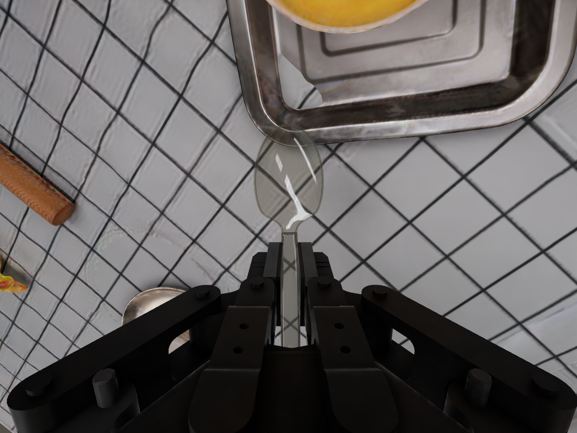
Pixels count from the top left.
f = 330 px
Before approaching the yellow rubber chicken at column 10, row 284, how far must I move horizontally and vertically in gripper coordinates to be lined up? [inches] 11.7 in to the left, 4.3 in down.
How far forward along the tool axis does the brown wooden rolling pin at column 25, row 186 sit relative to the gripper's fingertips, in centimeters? 14.8 cm.
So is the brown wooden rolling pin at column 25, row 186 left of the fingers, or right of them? Left.
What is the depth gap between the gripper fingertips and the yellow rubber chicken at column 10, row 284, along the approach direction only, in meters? 0.171 m.
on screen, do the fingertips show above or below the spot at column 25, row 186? Below.
